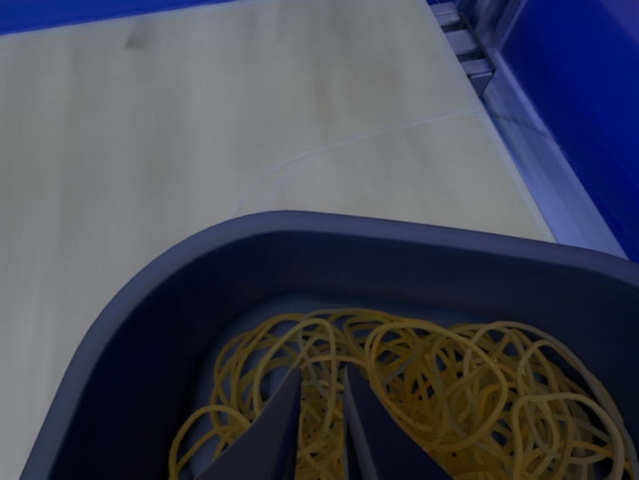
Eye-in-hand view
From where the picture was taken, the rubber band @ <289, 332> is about 12.9 centimeters away.
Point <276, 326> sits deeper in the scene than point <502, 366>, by 2.2 centimeters.
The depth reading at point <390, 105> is 19.5 centimeters.
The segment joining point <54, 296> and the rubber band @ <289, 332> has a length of 11.1 centimeters.
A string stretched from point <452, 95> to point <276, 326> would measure 16.3 centimeters.
